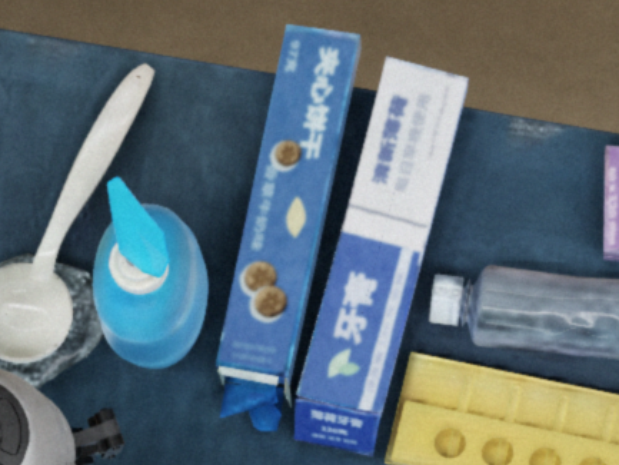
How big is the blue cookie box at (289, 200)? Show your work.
True size: about 23.7 cm
Endpoints: (254, 380), (323, 28)
Apparent size = sqrt((323 - 254)^2 + (380 - 28)^2) = 359 px
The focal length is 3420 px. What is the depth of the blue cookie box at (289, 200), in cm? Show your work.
Distance = focal length * true size / apparent size = 3420 * 23.7 / 359 = 225.8 cm
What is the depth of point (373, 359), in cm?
224.2
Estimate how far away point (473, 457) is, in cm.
225.6
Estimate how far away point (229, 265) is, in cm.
229.1
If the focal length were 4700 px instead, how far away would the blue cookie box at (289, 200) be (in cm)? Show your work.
Distance = focal length * true size / apparent size = 4700 * 23.7 / 359 = 310.3 cm
